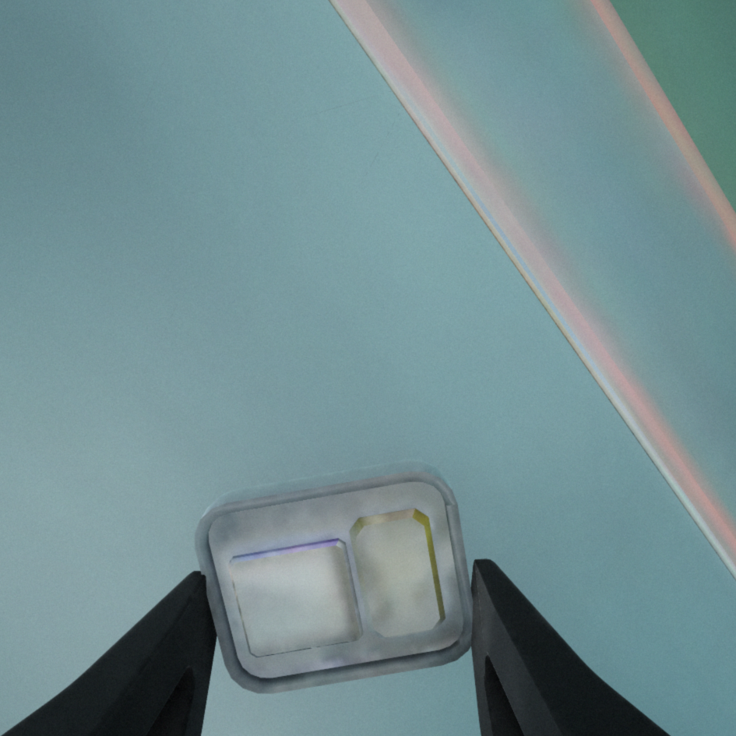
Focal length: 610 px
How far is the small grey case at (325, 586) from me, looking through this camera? approximately 10.2 centimeters
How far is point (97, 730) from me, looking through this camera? approximately 6.4 centimeters
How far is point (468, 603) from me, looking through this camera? approximately 10.3 centimeters
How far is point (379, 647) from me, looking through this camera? approximately 10.6 centimeters
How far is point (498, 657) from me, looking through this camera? approximately 8.4 centimeters
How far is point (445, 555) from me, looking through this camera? approximately 10.3 centimeters
